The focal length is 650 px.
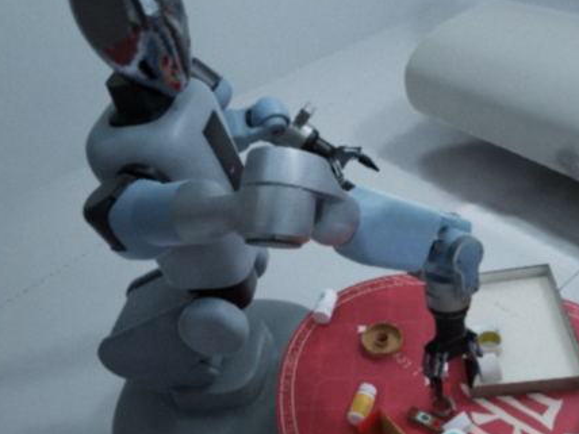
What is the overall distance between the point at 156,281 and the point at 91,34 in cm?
67.3

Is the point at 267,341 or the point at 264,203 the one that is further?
the point at 267,341

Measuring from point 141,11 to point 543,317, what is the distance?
94.8 cm

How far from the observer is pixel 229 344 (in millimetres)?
1310

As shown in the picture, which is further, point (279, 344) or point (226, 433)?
point (279, 344)

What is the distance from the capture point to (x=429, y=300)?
1.045 metres

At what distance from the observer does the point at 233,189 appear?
3.891 ft

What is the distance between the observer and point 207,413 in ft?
4.924

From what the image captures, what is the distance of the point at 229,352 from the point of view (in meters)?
1.327

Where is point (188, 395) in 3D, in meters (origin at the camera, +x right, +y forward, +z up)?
(-0.231, 1.484, -0.409)

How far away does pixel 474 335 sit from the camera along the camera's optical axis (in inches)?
43.18

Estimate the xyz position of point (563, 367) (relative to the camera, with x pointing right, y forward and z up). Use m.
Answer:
(0.508, 1.204, -0.279)

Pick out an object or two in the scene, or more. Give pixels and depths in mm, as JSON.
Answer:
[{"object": "yellow label pill bottle", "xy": [363, 394], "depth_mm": 1216}, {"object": "brown ring dish", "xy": [368, 346], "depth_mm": 1347}]

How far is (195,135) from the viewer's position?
109.5 centimetres

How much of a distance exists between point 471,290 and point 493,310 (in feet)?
1.275

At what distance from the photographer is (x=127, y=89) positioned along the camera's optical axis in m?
1.070

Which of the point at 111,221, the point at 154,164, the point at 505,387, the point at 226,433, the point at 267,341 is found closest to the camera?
the point at 111,221

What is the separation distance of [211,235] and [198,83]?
433 millimetres
